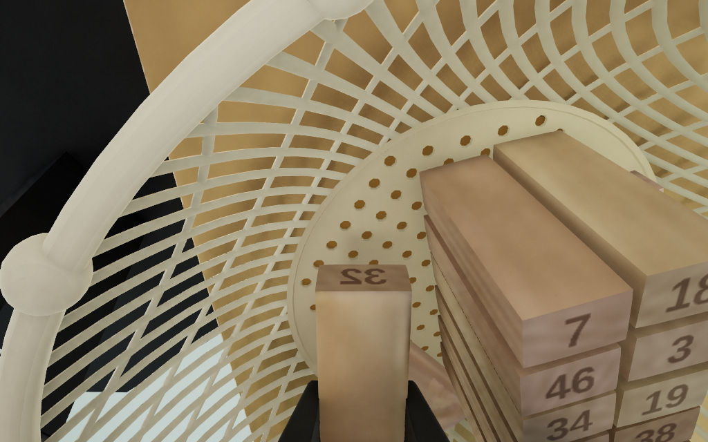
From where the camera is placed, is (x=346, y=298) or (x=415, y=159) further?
(x=415, y=159)

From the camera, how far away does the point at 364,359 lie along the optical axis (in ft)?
0.351

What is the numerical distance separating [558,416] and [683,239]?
45 mm

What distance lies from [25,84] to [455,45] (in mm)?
636

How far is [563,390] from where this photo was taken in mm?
96

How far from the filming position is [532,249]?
99 mm

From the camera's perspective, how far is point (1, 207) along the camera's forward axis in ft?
1.744

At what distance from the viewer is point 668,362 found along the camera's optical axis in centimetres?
9.7

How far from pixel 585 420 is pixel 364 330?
0.174ft

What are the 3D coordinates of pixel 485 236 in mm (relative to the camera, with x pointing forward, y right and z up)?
(106, 30, -4)

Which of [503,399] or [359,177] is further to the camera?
[359,177]

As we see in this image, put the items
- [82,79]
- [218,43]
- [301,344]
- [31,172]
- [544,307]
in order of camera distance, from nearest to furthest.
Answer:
1. [218,43]
2. [544,307]
3. [301,344]
4. [82,79]
5. [31,172]

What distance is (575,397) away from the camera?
0.321 feet

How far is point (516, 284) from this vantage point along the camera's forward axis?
0.091m

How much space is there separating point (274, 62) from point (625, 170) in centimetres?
9.5

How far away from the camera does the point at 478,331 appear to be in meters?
0.116

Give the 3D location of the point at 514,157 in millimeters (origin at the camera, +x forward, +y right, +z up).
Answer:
(130, 45, 18)
